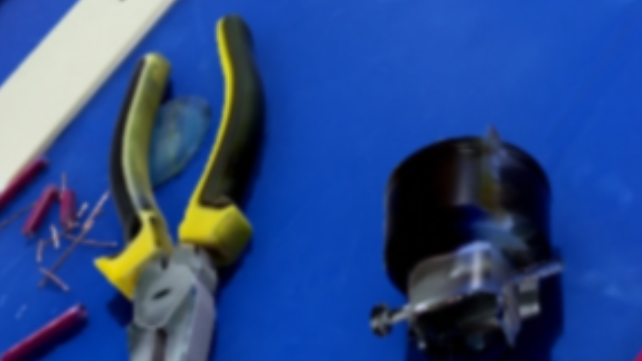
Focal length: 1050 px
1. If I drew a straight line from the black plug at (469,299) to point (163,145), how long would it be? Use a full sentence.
The distance from the black plug at (469,299) to point (163,145) is 162 mm.
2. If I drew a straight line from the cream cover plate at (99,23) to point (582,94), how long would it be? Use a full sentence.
The distance from the cream cover plate at (99,23) to point (582,94) is 238 mm.
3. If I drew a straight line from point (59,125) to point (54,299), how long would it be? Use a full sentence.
The distance from point (59,125) to point (54,299) is 90 mm.
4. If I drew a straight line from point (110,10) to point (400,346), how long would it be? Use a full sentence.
The distance from point (110,10) to point (400,346) is 249 mm.
